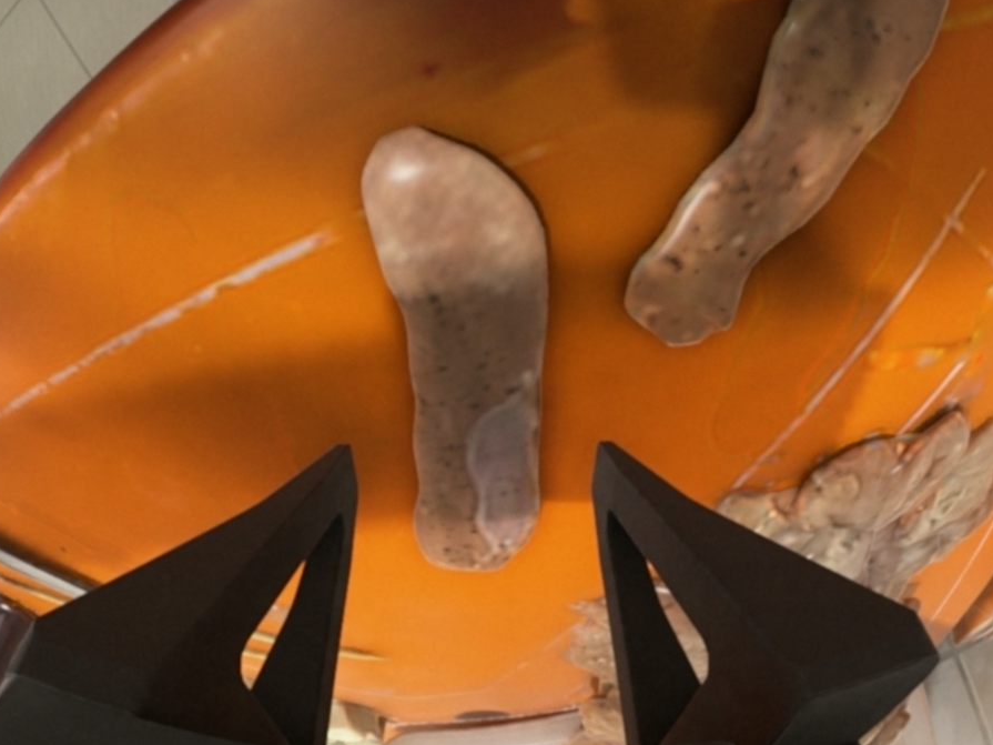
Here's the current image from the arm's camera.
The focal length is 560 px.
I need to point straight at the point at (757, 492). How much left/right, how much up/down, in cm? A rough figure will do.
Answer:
right: 9 and down: 3
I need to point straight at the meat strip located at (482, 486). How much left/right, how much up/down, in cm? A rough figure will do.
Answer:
right: 0 and down: 2
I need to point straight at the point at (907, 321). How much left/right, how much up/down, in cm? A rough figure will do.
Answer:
right: 11 and up: 3
